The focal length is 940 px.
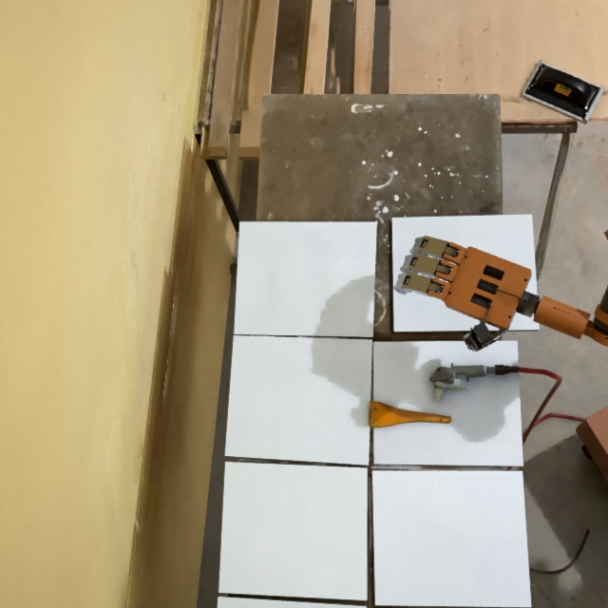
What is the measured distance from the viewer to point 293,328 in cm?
195.3

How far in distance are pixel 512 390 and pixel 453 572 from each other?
374 millimetres

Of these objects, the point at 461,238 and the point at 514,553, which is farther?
the point at 461,238

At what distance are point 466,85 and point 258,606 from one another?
1358 mm

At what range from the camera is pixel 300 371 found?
6.310 ft

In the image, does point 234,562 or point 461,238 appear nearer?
point 234,562

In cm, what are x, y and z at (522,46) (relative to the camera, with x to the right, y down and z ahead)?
(55.6, -65.5, 237.4)

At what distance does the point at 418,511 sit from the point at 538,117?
105.7 centimetres

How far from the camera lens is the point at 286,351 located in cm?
193.9

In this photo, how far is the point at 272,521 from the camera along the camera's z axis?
183.8 centimetres

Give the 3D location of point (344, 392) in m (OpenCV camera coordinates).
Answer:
(0.082, 0.181, 1.902)

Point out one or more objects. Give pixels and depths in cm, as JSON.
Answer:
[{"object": "black hand sanding block", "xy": [546, 80], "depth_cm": 227.7}, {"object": "red air hose", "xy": [543, 405], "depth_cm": 219.7}]

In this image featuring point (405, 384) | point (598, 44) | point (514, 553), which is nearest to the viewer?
point (514, 553)

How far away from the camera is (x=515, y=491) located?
1.813 metres

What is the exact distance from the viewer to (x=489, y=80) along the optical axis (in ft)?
7.722

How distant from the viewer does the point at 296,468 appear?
186.4cm

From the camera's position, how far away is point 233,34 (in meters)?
2.466

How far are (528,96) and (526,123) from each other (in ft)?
0.214
